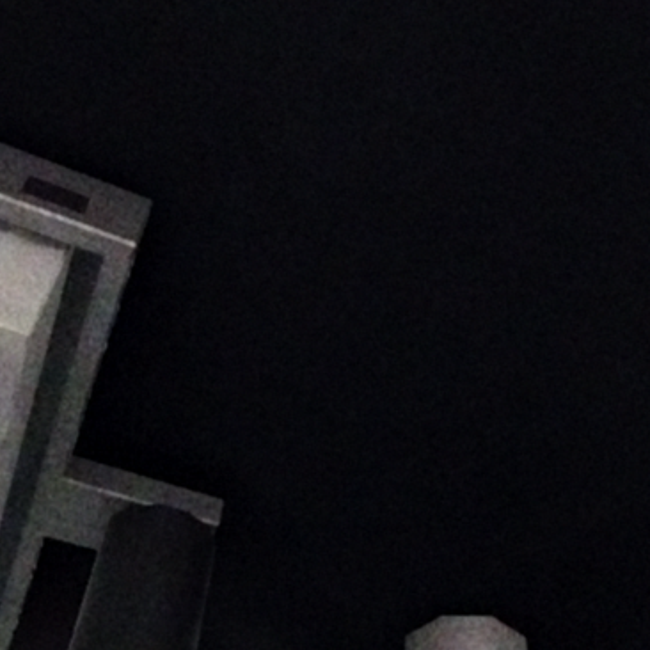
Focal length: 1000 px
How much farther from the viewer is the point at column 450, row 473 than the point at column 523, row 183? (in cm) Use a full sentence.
The point at column 450, row 473 is more remote from the camera than the point at column 523, row 183 by 3.2 centimetres.
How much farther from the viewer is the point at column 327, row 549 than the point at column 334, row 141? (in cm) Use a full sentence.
The point at column 327, row 549 is more remote from the camera than the point at column 334, row 141 by 4.7 centimetres.
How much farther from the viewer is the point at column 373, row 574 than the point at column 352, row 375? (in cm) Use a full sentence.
The point at column 373, row 574 is more remote from the camera than the point at column 352, row 375 by 2.8 centimetres.
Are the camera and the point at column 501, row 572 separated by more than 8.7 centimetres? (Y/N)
Y.
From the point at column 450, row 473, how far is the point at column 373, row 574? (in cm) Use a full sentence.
A straight line from the point at column 450, row 473 to the point at column 373, row 574 would be 2.8 centimetres long.
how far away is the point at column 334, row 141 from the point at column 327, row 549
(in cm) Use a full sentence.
The vector from the point at column 327, row 549 to the point at column 334, row 141 has a length of 7.5 centimetres.
